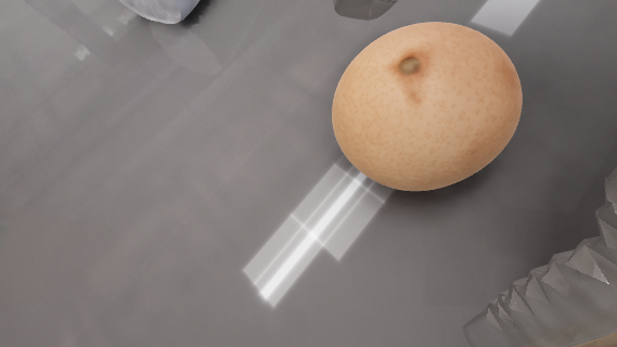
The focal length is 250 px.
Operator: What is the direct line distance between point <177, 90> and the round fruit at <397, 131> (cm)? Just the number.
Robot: 14.4
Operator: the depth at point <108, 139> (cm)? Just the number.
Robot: 15.1
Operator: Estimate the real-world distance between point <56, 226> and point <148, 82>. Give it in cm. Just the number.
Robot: 9.6
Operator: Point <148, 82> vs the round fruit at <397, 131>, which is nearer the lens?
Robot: round fruit at <397, 131>
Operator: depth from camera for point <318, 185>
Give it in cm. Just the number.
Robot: 11.7
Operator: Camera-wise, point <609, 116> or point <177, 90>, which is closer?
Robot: point <609, 116>
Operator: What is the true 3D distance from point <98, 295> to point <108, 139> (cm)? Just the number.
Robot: 8.7
